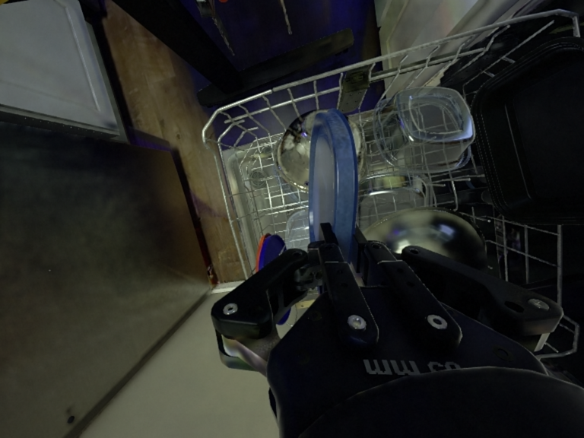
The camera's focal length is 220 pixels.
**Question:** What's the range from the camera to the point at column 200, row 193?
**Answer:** about 44.7 inches

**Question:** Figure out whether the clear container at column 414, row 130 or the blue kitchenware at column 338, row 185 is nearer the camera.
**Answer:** the blue kitchenware

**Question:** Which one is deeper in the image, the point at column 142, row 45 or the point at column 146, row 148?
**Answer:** the point at column 142, row 45

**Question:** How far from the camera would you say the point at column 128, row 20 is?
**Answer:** about 40.0 inches

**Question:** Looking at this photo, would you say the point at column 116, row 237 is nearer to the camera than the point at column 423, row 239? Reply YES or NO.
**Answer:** NO

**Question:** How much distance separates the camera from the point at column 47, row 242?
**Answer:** about 20.5 inches

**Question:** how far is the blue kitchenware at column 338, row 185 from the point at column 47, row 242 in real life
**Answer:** about 28.5 inches

